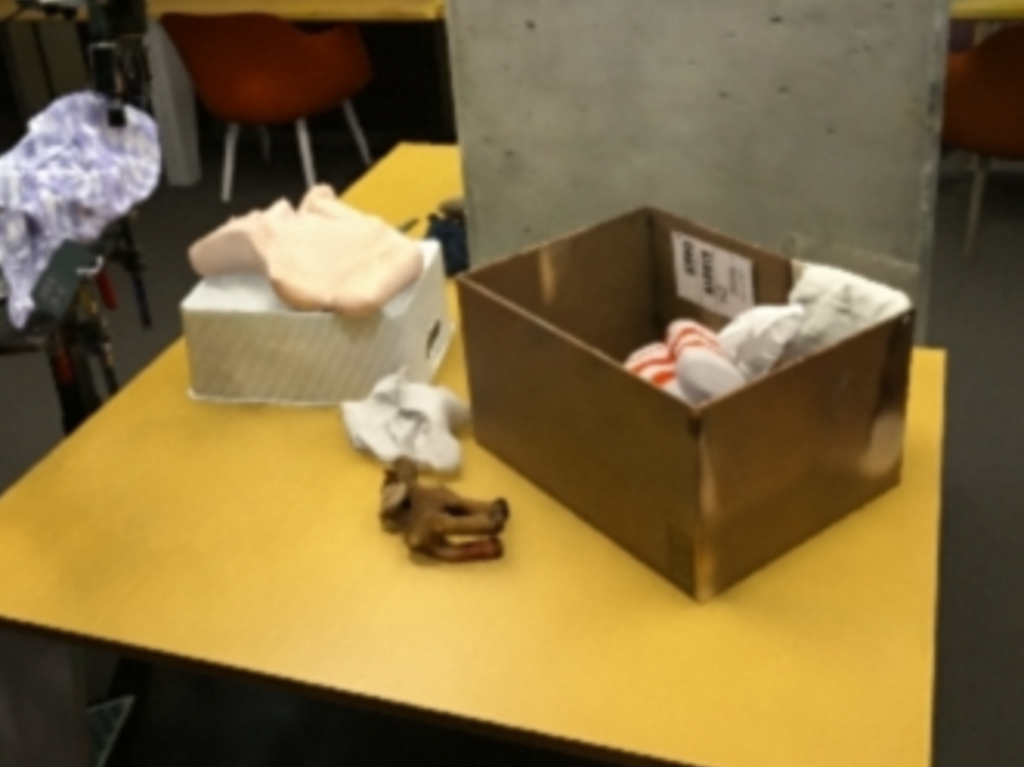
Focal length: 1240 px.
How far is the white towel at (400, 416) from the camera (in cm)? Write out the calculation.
Physical size ≈ 17.1 cm
Edges: (344, 405), (457, 428)
Apparent size = sqrt((457 - 344)^2 + (428 - 405)^2) = 115 px
Distance = focal length * physical size / apparent size = 1240 * 17.1 / 115 = 184.4 cm
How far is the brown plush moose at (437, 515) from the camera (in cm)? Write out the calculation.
Physical size ≈ 18.0 cm
Edges: (381, 490), (503, 545)
Apparent size = sqrt((503 - 381)^2 + (545 - 490)^2) = 134 px
Distance = focal length * physical size / apparent size = 1240 * 18.0 / 134 = 166.6 cm
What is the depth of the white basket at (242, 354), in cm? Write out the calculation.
Physical size ≈ 43.4 cm
Edges: (187, 355), (451, 313)
Apparent size = sqrt((451 - 187)^2 + (355 - 313)^2) = 267 px
Distance = focal length * physical size / apparent size = 1240 * 43.4 / 267 = 201.6 cm
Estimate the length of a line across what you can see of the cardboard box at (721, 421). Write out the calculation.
Physical size ≈ 60.3 cm
Edges: (461, 321), (893, 488)
Apparent size = sqrt((893 - 461)^2 + (488 - 321)^2) = 463 px
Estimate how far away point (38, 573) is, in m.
1.599
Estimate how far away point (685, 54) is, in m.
1.872
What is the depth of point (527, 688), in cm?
135.1
